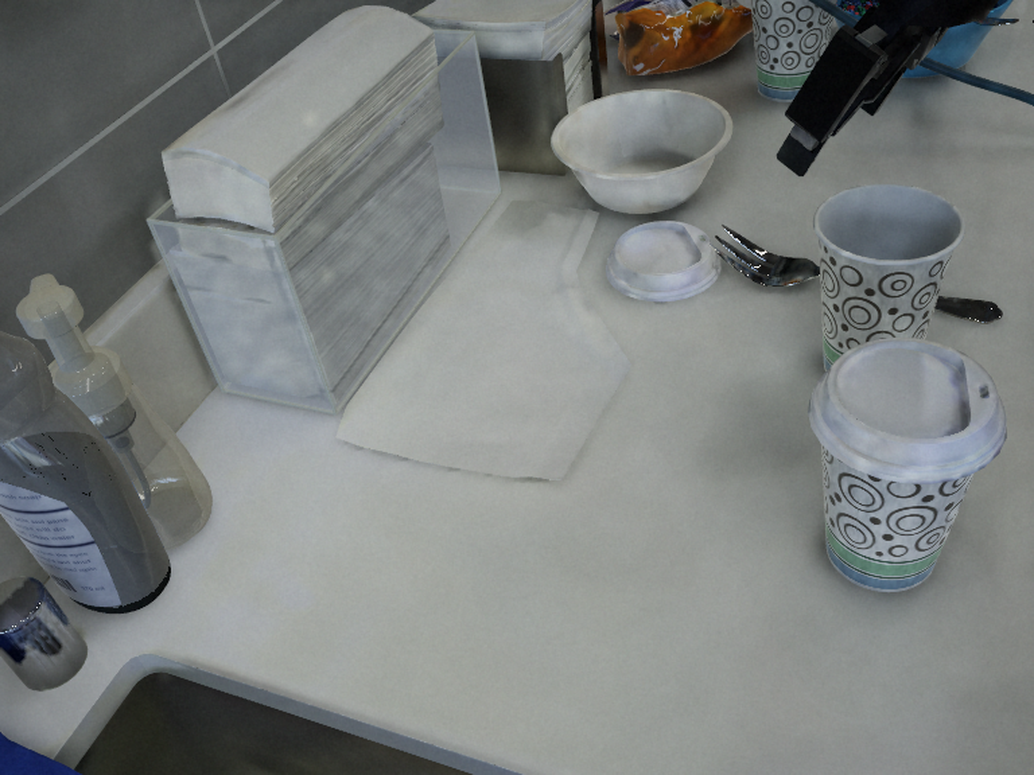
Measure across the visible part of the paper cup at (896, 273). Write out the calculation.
Real span ≈ 7.3 cm
Opposite edges: (820, 279), (946, 270)
Span in pixels = √((946 - 820)² + (279 - 270)²) = 126 px
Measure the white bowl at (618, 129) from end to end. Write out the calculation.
Real span ≈ 13.9 cm
Opposite edges: (553, 151), (720, 151)
Span in pixels = 720 - 553 = 167 px
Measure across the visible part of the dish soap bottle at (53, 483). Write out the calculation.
Real span ≈ 7.2 cm
Opposite edges: (5, 520), (108, 442)
Span in pixels = √((108 - 5)² + (520 - 442)²) = 129 px
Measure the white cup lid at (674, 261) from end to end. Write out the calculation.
Real span ≈ 8.9 cm
Opposite edges: (607, 261), (720, 261)
Span in pixels = 720 - 607 = 113 px
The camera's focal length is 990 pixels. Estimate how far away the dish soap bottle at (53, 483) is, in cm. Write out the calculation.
Distance from the camera = focal length · real span / span in pixels = 990 · 7.2 / 129 = 55.3 cm
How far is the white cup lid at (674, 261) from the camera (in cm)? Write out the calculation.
Distance from the camera = focal length · real span / span in pixels = 990 · 8.9 / 113 = 78.0 cm
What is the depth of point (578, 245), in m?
0.83
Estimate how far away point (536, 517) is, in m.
0.62
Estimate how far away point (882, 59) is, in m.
0.52
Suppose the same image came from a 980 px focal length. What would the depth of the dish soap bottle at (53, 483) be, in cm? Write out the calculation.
Distance from the camera = focal length · real span / span in pixels = 980 · 7.2 / 129 = 54.7 cm
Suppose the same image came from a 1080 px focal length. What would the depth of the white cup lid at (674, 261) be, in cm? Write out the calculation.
Distance from the camera = focal length · real span / span in pixels = 1080 · 8.9 / 113 = 85.1 cm
